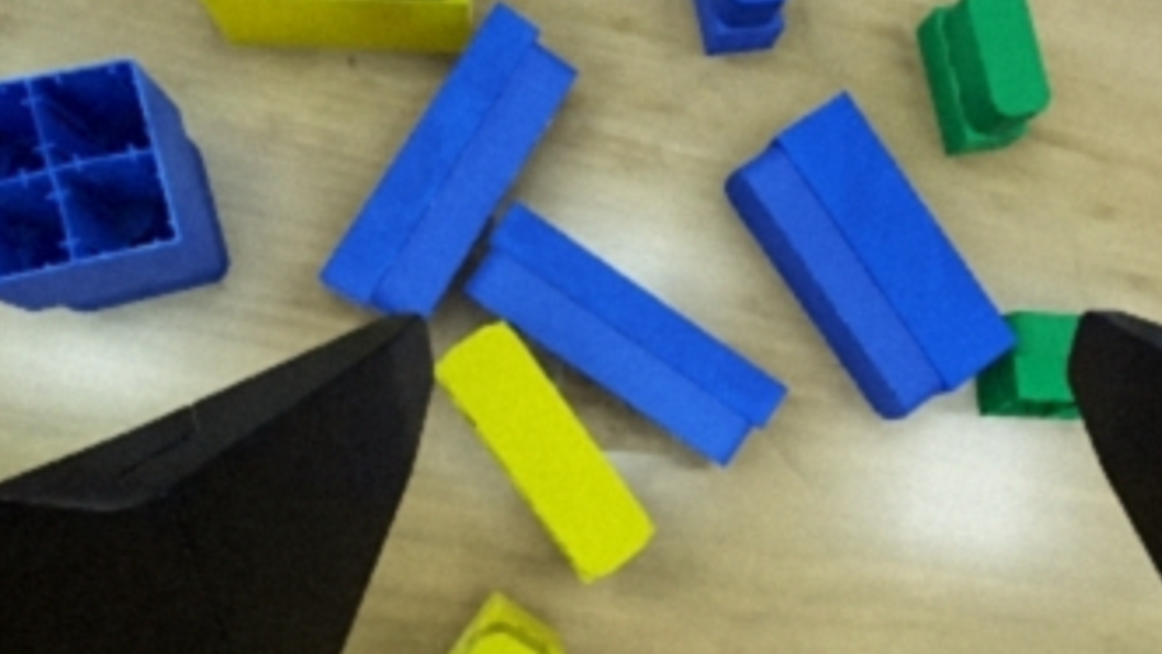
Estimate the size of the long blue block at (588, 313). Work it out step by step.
Physical span: about 12.4 cm
Opposite edges: (492, 248), (760, 429)
Apparent span = sqrt((760 - 492)^2 + (429 - 248)^2) = 323 px
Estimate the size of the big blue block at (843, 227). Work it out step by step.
Physical span: about 12.6 cm
Opposite edges: (778, 133), (955, 388)
Apparent span = sqrt((955 - 778)^2 + (388 - 133)^2) = 310 px
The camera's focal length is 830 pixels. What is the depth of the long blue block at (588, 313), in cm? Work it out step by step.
Depth = focal length * physical span / apparent span = 830 * 12.4 / 323 = 31.9 cm
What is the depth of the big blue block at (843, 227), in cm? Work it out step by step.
Depth = focal length * physical span / apparent span = 830 * 12.6 / 310 = 33.7 cm
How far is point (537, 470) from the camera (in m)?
0.275
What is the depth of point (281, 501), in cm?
7.7
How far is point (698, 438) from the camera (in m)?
0.318
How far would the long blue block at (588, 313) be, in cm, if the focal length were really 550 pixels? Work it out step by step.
Depth = focal length * physical span / apparent span = 550 * 12.4 / 323 = 21.1 cm
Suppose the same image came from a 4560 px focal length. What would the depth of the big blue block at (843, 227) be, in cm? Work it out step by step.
Depth = focal length * physical span / apparent span = 4560 * 12.6 / 310 = 185.3 cm
